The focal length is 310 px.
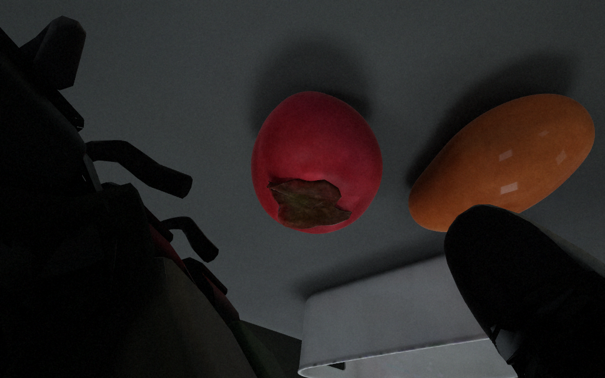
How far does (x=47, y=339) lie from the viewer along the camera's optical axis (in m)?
0.01

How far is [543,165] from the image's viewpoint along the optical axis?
165mm

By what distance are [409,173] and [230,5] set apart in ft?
0.56

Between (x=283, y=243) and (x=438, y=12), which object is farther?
(x=283, y=243)

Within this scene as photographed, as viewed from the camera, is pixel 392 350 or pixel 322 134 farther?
pixel 392 350

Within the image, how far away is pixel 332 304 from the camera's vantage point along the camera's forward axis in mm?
388

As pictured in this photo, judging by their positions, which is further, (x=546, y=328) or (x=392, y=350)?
(x=392, y=350)

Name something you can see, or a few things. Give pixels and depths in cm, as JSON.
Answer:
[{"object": "red tomato", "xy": [326, 142], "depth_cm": 15.0}, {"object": "orange oval fruit", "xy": [555, 137], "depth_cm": 16.1}]

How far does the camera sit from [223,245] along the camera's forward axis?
1.090 feet

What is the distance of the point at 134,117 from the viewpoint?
0.21m

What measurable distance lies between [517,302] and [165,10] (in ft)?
0.62

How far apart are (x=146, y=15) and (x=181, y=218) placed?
14.8cm

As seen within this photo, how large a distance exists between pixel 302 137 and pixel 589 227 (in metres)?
0.32

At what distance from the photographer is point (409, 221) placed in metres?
0.30

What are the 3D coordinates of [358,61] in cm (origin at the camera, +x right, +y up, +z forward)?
(3.2, 7.3, 17.7)

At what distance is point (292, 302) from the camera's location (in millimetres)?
452

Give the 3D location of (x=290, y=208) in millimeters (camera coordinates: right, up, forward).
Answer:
(-7, -11, 178)

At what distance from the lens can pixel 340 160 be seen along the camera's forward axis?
0.497 feet
